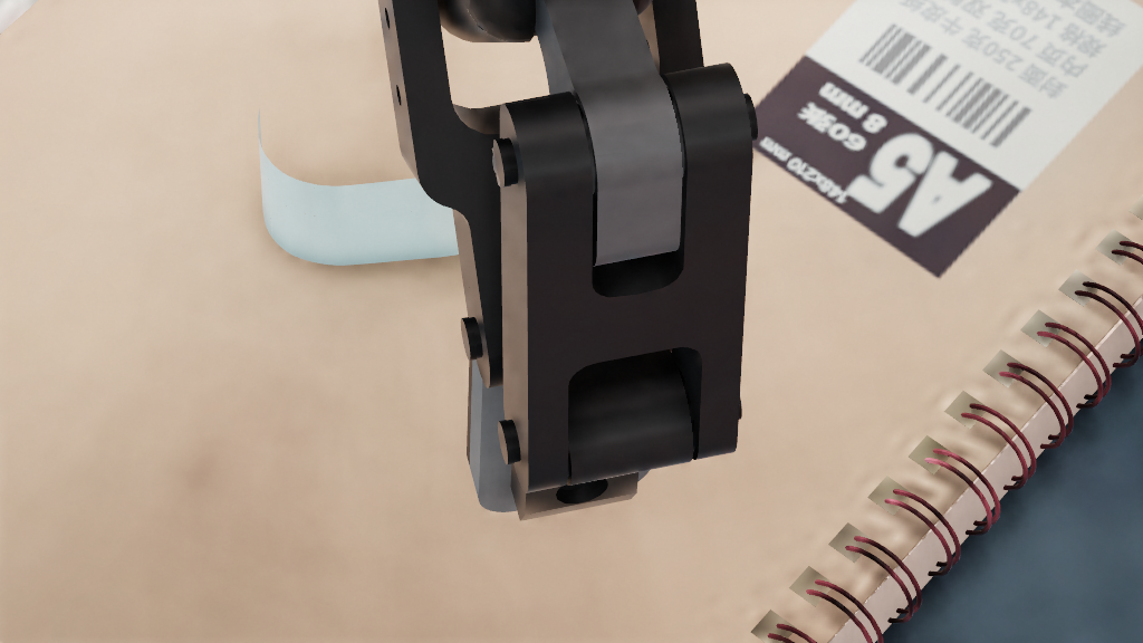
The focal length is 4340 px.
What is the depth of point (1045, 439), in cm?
59.1
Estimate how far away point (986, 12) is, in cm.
61.7
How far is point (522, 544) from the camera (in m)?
0.57
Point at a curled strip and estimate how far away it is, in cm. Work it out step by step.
Location: (387, 227)
Endpoints: (261, 175), (442, 256)
Span in pixels = √((442 − 261)² + (256 − 175)²) = 198 px
Real span ≈ 2.8 cm
Depth = focal length × real span / span in pixels = 4340 × 2.8 / 198 = 61.4 cm
